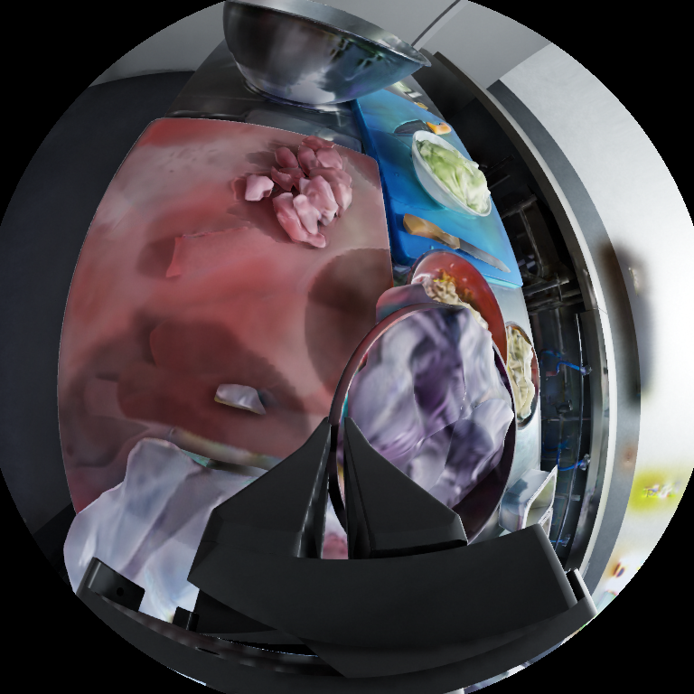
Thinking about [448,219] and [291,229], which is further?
[448,219]

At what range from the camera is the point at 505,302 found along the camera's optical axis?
432 millimetres

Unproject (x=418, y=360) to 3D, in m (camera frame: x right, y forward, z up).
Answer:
(0.041, 0.141, -0.008)

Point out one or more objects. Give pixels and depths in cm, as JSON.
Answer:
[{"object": "diced raw meat", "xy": [286, 201], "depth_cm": 20.0}]

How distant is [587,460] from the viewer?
68.8cm

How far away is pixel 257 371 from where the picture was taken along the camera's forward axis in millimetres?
187

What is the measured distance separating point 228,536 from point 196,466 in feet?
0.46

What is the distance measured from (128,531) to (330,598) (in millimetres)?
157

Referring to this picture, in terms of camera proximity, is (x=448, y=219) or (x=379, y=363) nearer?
(x=379, y=363)

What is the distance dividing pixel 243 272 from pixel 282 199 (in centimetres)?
7.7

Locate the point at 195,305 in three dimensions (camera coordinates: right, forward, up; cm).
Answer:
(-11.8, 17.1, 3.2)

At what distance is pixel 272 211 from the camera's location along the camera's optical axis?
0.696 feet

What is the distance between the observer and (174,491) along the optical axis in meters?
0.12

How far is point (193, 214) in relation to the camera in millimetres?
176

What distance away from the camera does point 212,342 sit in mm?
174

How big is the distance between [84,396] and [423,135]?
1.729 feet

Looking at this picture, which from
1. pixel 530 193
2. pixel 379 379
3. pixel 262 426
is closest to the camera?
pixel 379 379

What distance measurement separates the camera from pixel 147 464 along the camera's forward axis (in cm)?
12.0
